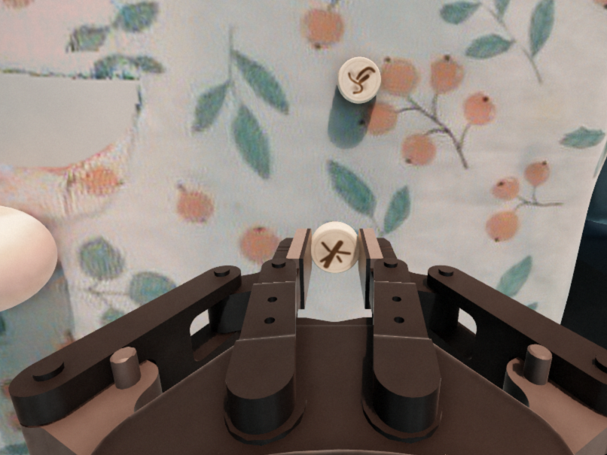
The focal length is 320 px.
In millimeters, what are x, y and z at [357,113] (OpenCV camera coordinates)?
(35, -71, 187)

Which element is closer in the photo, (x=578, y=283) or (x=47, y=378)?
(x=47, y=378)

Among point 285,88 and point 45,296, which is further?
point 45,296

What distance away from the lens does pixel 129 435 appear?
63 millimetres

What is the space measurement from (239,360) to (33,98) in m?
0.229

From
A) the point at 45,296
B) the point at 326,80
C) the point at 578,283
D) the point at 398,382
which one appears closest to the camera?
the point at 398,382

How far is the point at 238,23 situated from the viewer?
0.588 ft

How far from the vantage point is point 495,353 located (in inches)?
3.33

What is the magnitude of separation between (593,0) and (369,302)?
0.207m

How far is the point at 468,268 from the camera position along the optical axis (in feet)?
0.696

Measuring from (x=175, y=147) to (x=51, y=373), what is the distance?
6.22 inches

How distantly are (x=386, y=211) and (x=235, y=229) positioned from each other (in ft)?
0.333

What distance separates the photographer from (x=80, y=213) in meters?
0.231

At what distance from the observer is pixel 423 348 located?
6.3 centimetres

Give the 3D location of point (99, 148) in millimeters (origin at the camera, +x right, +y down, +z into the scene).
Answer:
(-123, -51, 215)

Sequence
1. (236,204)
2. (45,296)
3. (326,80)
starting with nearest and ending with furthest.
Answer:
(326,80) < (236,204) < (45,296)

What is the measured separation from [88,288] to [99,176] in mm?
82

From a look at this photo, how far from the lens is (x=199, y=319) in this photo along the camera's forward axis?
25.1 cm

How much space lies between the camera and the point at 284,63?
18.4cm

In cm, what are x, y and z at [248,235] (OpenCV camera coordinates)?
(-3.3, 0.3, 22.4)

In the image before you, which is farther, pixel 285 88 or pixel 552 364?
pixel 285 88

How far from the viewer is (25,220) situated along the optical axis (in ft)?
0.688

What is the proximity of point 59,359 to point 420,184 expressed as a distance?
0.183 m
